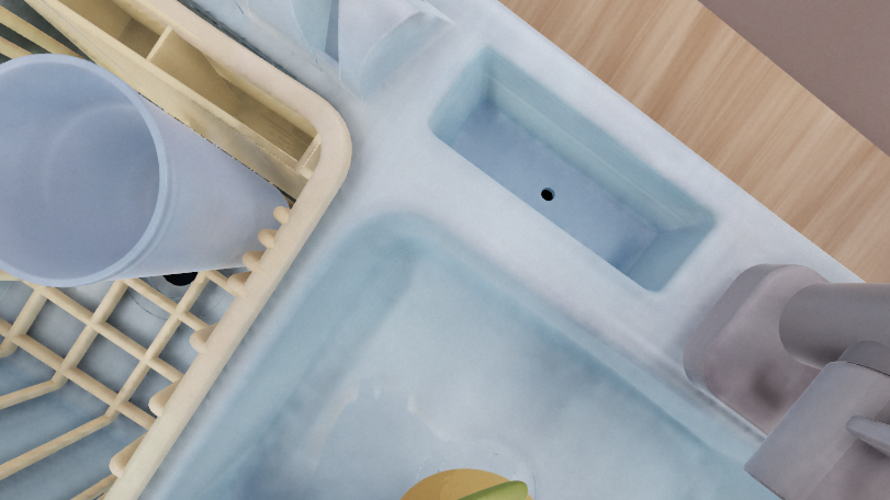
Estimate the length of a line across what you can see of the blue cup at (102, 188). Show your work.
Actual size ≈ 4.7 cm
Edge pixels: (36, 283), (159, 108)
Size in the image = √((159 − 36)² + (283 − 108)²) = 214 px
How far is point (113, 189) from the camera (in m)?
0.117
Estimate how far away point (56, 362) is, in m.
0.176
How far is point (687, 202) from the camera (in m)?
0.129
